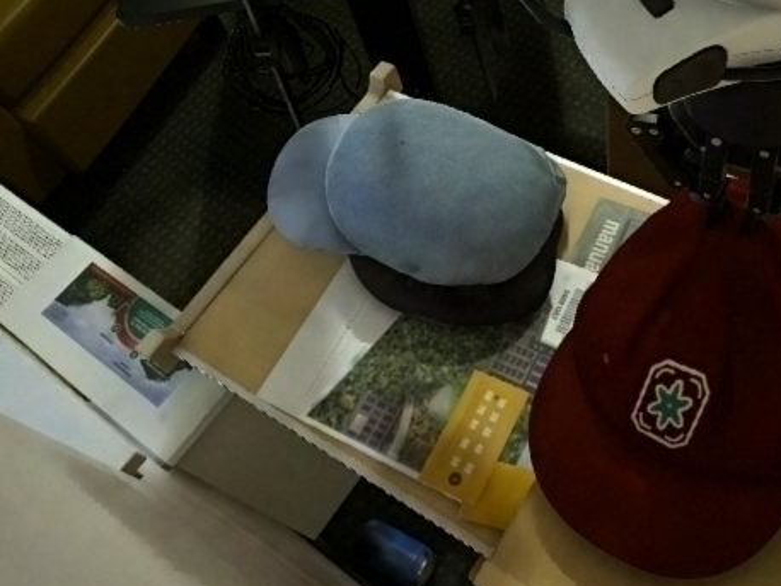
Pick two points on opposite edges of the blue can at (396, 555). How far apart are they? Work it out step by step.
Actual size: about 12.9 cm
Edges: (358, 534), (430, 573)
Size in pixels = sqrt((430 - 358)^2 + (573 - 534)^2) = 82 px
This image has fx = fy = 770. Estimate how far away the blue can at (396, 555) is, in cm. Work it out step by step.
Distance from the camera = focal length * actual size / size in pixels = 770 * 12.9 / 82 = 121.1 cm
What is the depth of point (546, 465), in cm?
52.6
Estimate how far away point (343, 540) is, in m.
1.276
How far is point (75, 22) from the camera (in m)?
1.575
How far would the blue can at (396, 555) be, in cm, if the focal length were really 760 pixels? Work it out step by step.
Distance from the camera = focal length * actual size / size in pixels = 760 * 12.9 / 82 = 119.6 cm
